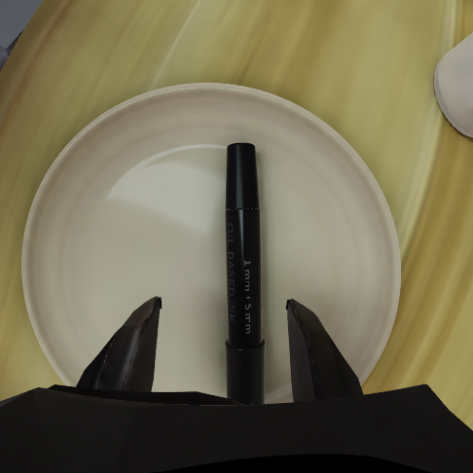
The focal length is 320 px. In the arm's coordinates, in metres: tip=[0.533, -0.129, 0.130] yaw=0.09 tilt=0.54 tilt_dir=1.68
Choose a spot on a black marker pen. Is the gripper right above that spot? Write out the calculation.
Black marker pen: pixel (248, 236)
Going straight down, the gripper lands at: (227, 284)
Error right in the image ≈ 0.009 m
Error up in the image ≈ 0.022 m
Image right, in the arm's axes = (cos(yaw), sin(yaw)) = (cos(0.09), sin(0.09)) = (0.996, 0.090)
Image up, in the arm's axes = (-sin(yaw), cos(yaw)) = (-0.090, 0.996)
Move = error right × image right + error up × image up = 0.009 × (0.996, 0.090) + 0.022 × (-0.090, 0.996) = (0.007, 0.023) m
Target = tip + move = (0.533, -0.129) + (0.007, 0.023) = (0.540, -0.106) m
Distance to move = √(0.007² + 0.023²) = 0.024 m
Lined up (within 0.02 m)? 0.024 ≥ 0.02, so no
